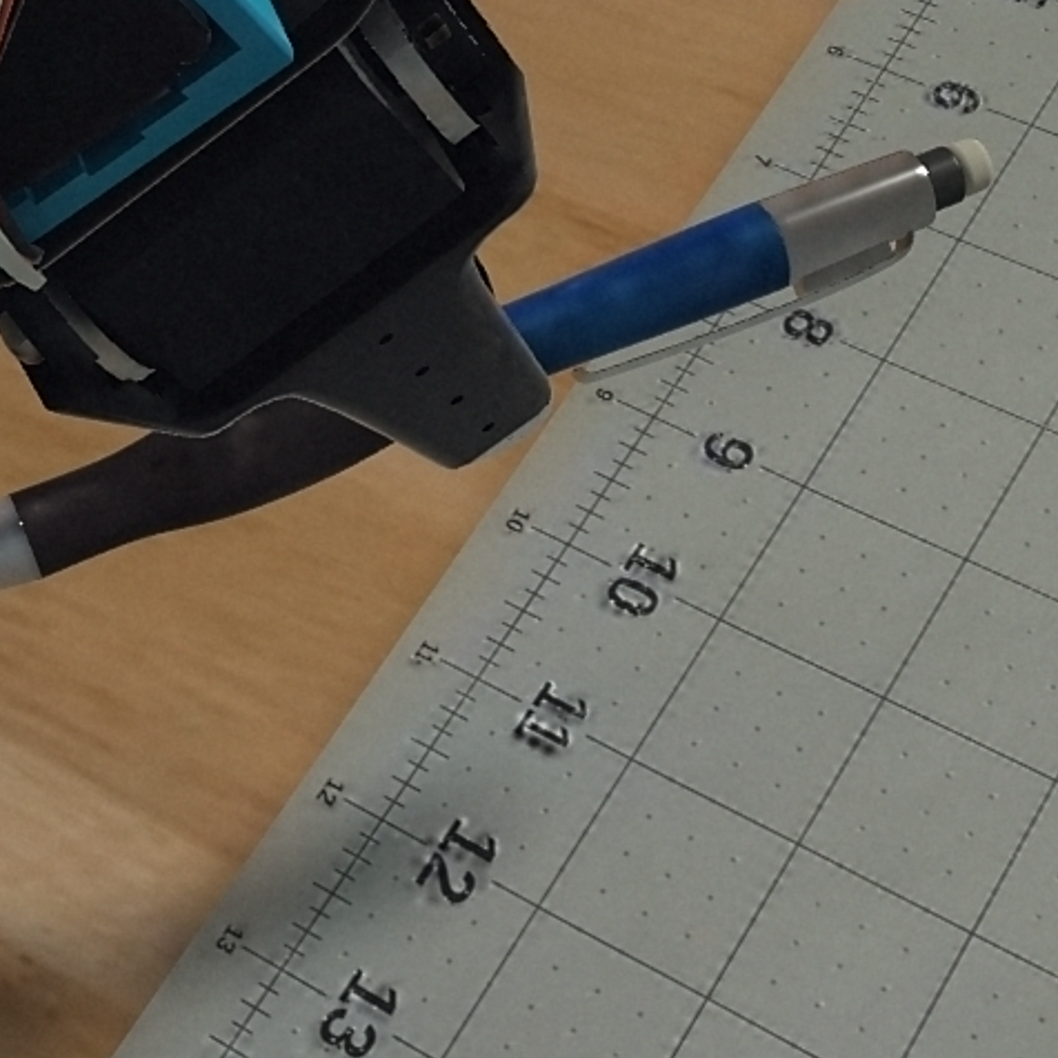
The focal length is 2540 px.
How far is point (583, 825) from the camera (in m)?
0.347
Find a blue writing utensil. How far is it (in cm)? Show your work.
Pixel: (812, 227)
Endpoints: (736, 209), (778, 315)
Size in pixels = sqrt((778 - 736)^2 + (315 - 209)^2) = 114 px
Real size ≈ 1.3 cm
Depth = focal length * real size / size in pixels = 2540 * 1.3 / 114 = 29.0 cm
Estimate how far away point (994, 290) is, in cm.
38.2
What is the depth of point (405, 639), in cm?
36.5
